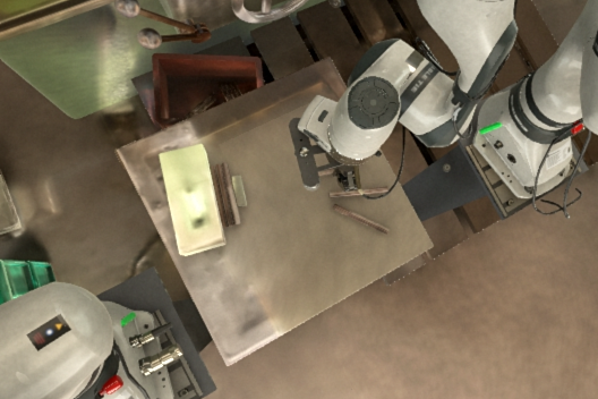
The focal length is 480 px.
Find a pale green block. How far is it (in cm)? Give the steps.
Location: (187, 172)
Opposite edges: (180, 148), (202, 250)
Span in pixels = √((202 − 180)² + (250 − 148)²) = 104 px
Real span ≈ 19.3 cm
Distance = focal length × real span ÷ span in pixels = 480 × 19.3 ÷ 104 = 89.1 cm
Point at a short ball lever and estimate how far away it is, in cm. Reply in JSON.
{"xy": [145, 35], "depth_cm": 90.2}
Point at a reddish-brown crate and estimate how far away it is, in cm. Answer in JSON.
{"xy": [185, 87], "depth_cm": 155.6}
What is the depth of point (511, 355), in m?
1.751
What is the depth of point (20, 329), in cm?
43.6
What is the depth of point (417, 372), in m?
1.677
